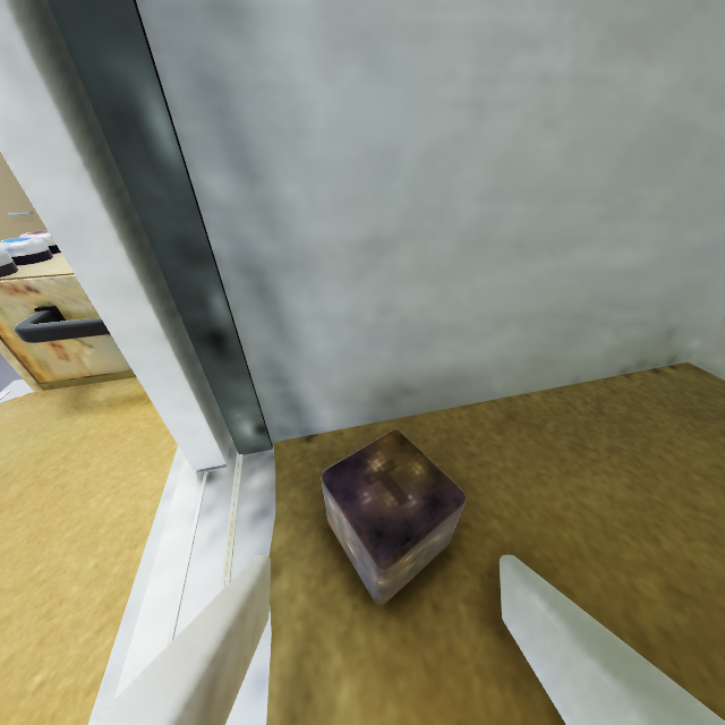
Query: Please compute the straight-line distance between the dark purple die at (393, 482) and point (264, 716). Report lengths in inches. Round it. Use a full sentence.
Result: The segment joining the dark purple die at (393, 482) and point (264, 716) has a length of 3 in.
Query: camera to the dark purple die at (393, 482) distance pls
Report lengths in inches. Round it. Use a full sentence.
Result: The dark purple die at (393, 482) lies at roughly 4 in from the camera.
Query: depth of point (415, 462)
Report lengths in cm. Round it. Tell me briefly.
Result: Point (415, 462) appears at a camera distance of 10 cm.
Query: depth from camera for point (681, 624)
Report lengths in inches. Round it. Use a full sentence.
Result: From where the picture was taken, point (681, 624) is about 4 in away.
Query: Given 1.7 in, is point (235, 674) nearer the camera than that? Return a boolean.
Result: False
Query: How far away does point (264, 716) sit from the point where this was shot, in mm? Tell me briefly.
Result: Measured from the camera, point (264, 716) is 82 mm away.
